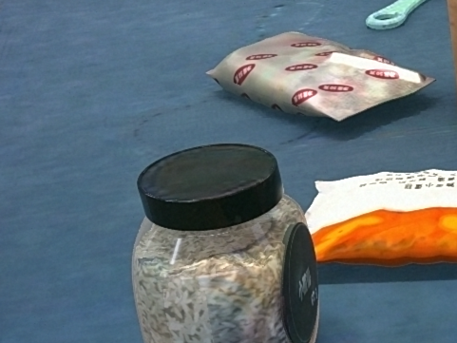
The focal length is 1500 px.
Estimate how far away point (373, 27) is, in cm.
115.1
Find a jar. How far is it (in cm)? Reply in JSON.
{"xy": [236, 317], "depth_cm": 64.8}
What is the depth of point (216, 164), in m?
0.678
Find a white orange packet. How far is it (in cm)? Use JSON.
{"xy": [346, 230], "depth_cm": 78.4}
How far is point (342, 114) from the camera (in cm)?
95.2
